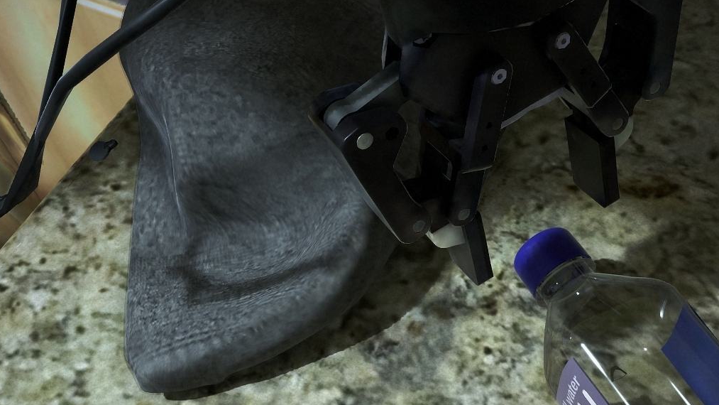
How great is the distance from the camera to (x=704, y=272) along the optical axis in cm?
44.5

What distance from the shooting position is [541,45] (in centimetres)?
30.5

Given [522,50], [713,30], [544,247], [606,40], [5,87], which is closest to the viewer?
[522,50]

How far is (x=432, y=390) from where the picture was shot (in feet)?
1.391

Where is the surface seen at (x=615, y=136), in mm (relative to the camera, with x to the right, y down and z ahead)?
(99, -26, 359)

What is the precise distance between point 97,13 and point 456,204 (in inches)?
21.49

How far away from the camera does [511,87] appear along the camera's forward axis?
31.3cm

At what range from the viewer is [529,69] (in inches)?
12.28

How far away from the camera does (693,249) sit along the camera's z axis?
0.453 m

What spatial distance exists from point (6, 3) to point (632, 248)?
63.9 centimetres

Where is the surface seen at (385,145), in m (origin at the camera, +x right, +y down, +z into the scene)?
(0.008, -0.018, 0.297)

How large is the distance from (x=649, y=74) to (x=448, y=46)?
93 mm

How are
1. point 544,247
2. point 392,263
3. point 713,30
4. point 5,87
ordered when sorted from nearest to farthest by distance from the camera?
point 544,247
point 392,263
point 713,30
point 5,87

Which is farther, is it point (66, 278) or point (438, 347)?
point (66, 278)

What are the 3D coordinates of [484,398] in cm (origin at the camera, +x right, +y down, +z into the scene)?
(5.7, 8.9, 41.9)

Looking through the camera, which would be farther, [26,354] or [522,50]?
[26,354]

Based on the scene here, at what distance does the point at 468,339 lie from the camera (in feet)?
1.433

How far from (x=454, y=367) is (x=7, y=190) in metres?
1.000

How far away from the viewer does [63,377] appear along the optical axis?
0.446m

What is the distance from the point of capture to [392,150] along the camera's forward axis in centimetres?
29.9

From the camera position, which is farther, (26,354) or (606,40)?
(26,354)

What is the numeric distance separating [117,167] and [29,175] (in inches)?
7.68

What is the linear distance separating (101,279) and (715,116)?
338mm
